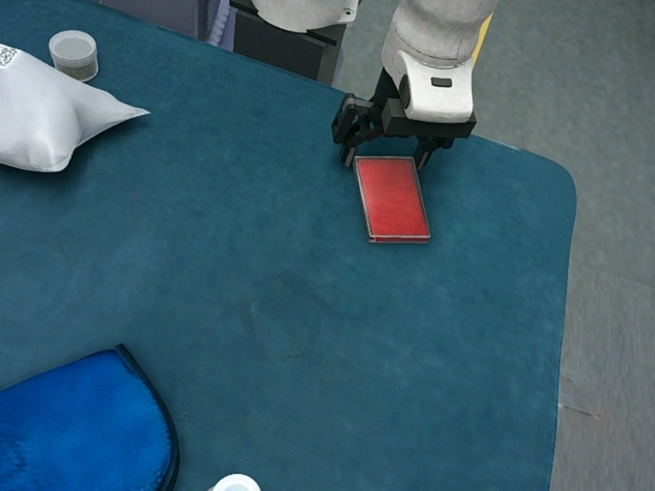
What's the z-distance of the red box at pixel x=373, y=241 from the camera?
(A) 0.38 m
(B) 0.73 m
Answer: B
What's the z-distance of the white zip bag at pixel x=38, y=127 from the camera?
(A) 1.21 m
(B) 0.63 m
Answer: B
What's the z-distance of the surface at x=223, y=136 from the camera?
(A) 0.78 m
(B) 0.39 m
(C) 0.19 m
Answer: A
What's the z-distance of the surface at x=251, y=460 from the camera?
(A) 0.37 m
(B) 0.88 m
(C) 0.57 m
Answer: C
